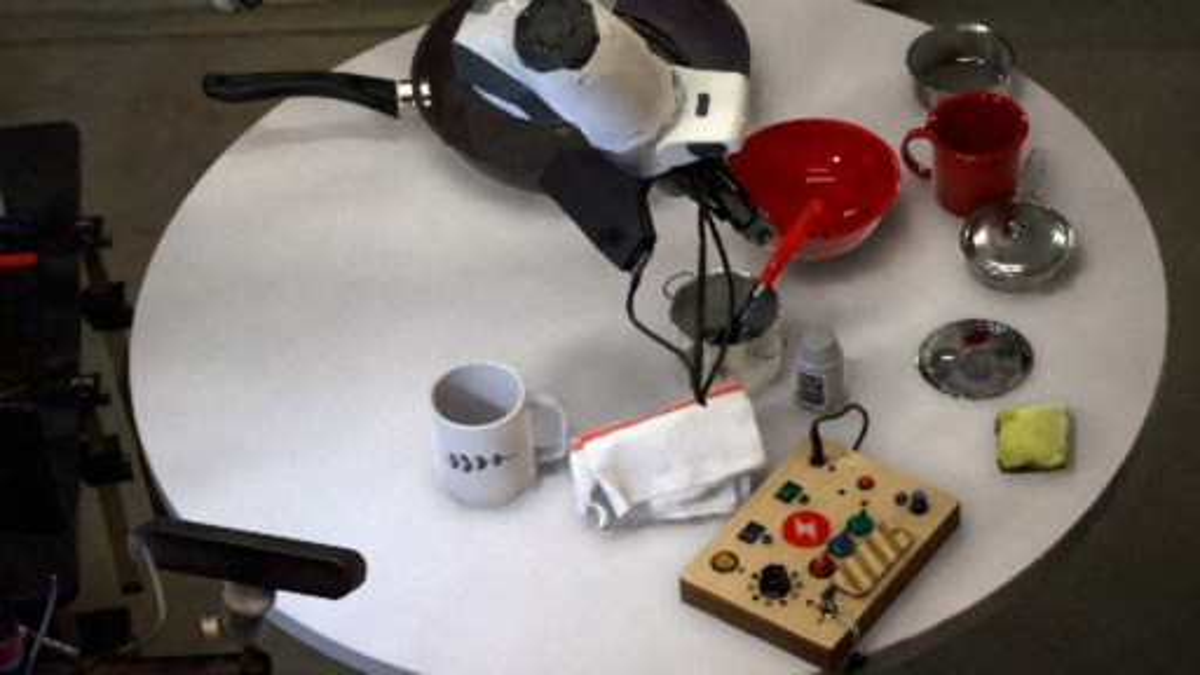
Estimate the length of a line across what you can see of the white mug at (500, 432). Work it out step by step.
Real size ≈ 11.9 cm
Endpoints: (500, 363), (500, 505)
Size in the image = 505 - 363 = 142 px
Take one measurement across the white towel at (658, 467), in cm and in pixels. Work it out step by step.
Real size ≈ 16.1 cm
Endpoints: (574, 492), (761, 438)
Size in the image = √((761 - 574)² + (492 - 438)²) = 195 px
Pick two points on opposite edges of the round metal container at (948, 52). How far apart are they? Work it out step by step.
Real size ≈ 10.0 cm
Endpoints: (907, 69), (1014, 49)
Size in the image = √((1014 - 907)² + (69 - 49)²) = 109 px
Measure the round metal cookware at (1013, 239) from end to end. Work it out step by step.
Real size ≈ 9.5 cm
Endpoints: (963, 239), (1072, 239)
Size in the image = 1072 - 963 = 109 px
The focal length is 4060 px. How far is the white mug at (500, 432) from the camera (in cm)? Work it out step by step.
Depth = focal length · real size / size in the image = 4060 · 11.9 / 142 = 340.2 cm
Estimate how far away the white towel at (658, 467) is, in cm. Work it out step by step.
Depth = focal length · real size / size in the image = 4060 · 16.1 / 195 = 335.2 cm
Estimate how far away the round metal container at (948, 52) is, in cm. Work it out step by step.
Depth = focal length · real size / size in the image = 4060 · 10.0 / 109 = 372.5 cm
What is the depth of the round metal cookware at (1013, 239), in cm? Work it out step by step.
Depth = focal length · real size / size in the image = 4060 · 9.5 / 109 = 353.9 cm
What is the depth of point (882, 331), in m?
3.518
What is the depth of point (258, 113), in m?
4.933
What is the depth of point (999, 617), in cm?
425.3
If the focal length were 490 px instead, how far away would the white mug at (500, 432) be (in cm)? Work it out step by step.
Depth = focal length · real size / size in the image = 490 · 11.9 / 142 = 41.1 cm
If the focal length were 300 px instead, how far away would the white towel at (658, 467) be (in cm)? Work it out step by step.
Depth = focal length · real size / size in the image = 300 · 16.1 / 195 = 24.8 cm
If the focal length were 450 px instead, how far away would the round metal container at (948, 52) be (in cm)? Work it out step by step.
Depth = focal length · real size / size in the image = 450 · 10.0 / 109 = 41.3 cm
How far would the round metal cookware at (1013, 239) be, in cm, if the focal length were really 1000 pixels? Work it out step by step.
Depth = focal length · real size / size in the image = 1000 · 9.5 / 109 = 87.2 cm
